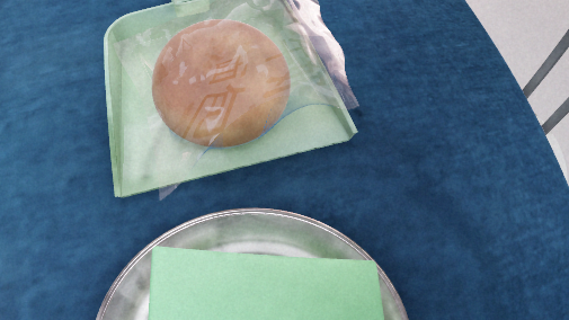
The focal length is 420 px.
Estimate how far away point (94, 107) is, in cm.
23.6
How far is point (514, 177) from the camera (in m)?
0.208
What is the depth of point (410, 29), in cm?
25.8
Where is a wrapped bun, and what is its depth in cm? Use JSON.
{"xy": [265, 40], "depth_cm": 19.1}
